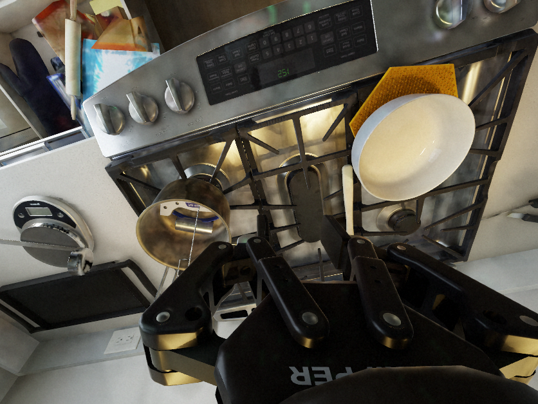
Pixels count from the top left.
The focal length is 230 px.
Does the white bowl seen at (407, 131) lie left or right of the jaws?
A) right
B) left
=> A
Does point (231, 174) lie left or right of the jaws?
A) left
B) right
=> A
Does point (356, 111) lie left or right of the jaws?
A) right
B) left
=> A
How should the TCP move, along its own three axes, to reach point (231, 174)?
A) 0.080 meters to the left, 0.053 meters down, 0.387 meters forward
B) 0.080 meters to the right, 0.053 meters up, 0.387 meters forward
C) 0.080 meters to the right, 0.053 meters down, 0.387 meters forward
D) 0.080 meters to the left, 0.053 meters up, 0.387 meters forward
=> A
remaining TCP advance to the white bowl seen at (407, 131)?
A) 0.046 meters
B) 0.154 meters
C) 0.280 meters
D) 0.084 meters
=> C
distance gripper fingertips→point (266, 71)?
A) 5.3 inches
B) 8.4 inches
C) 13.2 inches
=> C
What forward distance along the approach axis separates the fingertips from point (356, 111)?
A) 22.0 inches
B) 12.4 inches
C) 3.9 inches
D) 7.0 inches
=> B
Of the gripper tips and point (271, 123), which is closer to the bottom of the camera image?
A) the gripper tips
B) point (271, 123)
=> A
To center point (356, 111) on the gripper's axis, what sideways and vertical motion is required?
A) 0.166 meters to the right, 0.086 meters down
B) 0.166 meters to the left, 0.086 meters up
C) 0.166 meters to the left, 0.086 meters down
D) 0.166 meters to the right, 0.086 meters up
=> D
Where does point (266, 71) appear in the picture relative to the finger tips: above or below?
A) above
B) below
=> A
